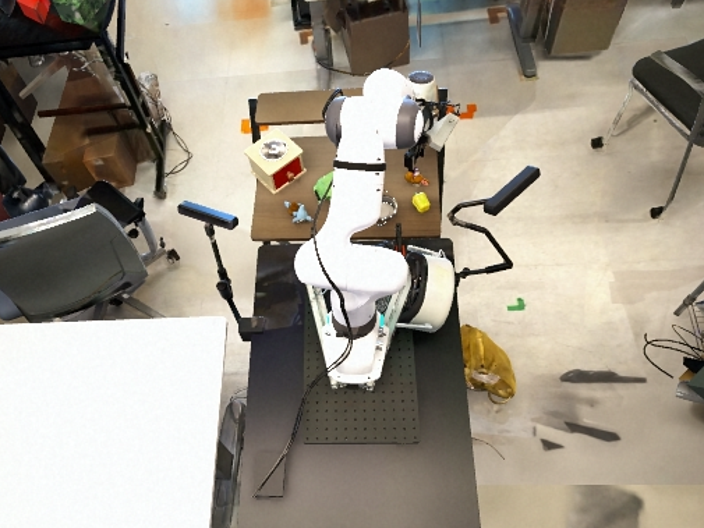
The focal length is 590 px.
Operator: Which one is more in the foreground, the drawer box at <293, 170> or point <319, 134>?
Robot: The drawer box at <293, 170>, I think.
Operator: I'd like the distance from the camera to point <421, 195>.
Robot: I'd estimate 2.0 m.
Operator: Which of point <533, 284> and point <386, 509> is at the front, depth-wise?
Robot: Point <386, 509>, by the look of it.
Operator: Could you estimate how far point <464, 99> is from the camera?
Robot: Close to 3.2 m.
Operator: Estimate depth: point <317, 329>.
Robot: 1.7 m or so.
Operator: Depth to point <244, 218>, please.
Robot: Depth: 2.9 m.
